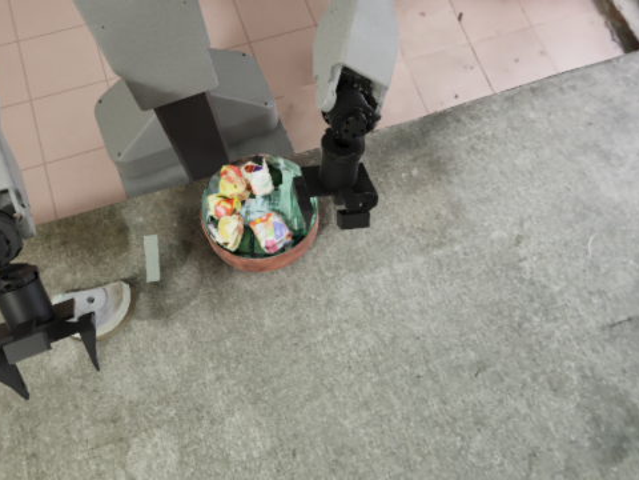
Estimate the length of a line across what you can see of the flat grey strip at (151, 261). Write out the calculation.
True size ≈ 9.3 cm
Endpoints: (150, 236), (153, 281)
Apparent size = √((153 − 150)² + (281 − 236)²) = 45 px
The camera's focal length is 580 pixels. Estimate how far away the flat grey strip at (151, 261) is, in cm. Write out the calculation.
Depth = focal length × true size / apparent size = 580 × 9.3 / 45 = 119.9 cm
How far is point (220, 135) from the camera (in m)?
1.404
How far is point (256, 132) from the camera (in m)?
1.743
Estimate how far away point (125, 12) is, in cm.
94.5
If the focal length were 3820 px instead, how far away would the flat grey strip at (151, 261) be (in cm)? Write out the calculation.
Depth = focal length × true size / apparent size = 3820 × 9.3 / 45 = 789.5 cm
